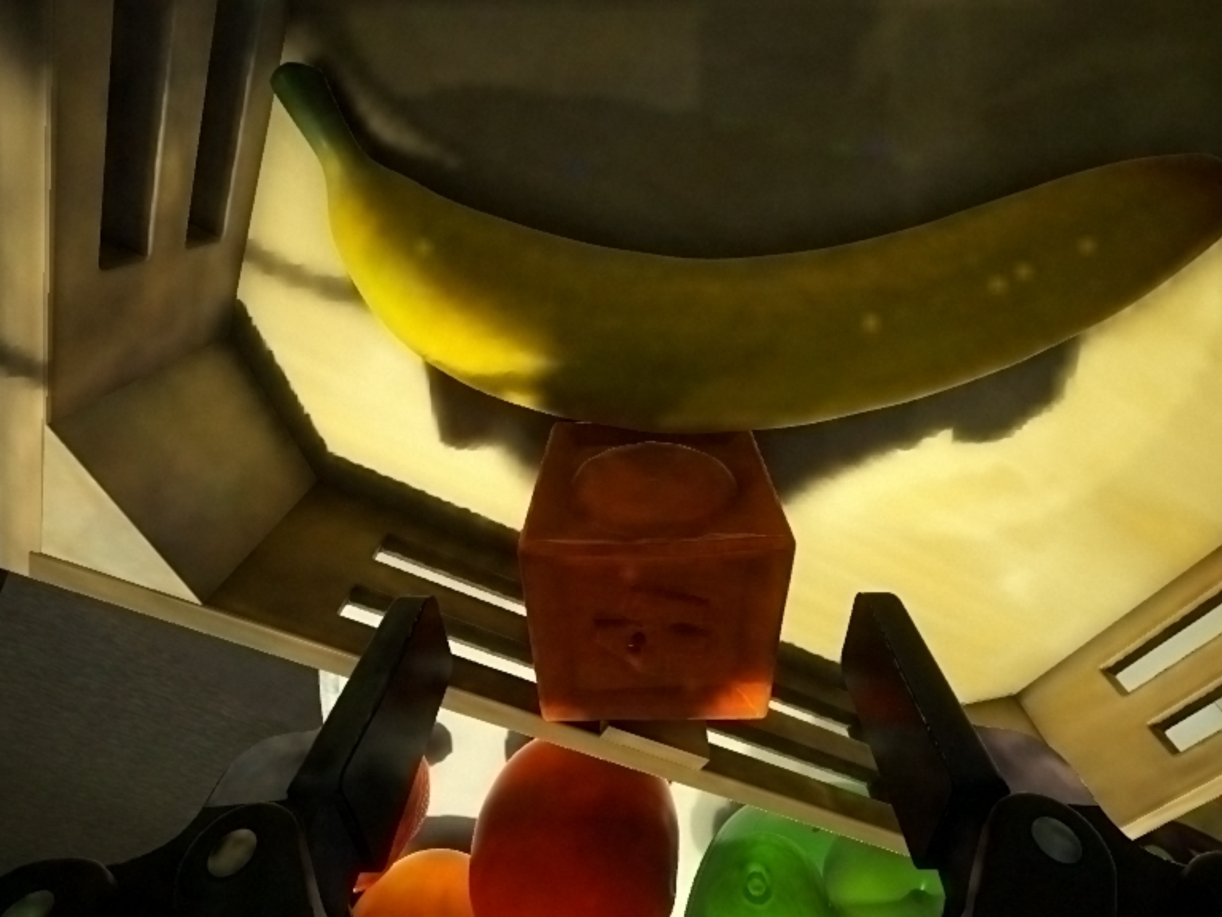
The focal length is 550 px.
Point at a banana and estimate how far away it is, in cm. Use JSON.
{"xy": [481, 298], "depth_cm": 9.9}
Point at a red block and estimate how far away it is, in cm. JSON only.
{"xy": [619, 570], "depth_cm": 11.2}
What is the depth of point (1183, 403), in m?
0.15
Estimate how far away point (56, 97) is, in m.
0.07
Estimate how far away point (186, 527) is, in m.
0.12
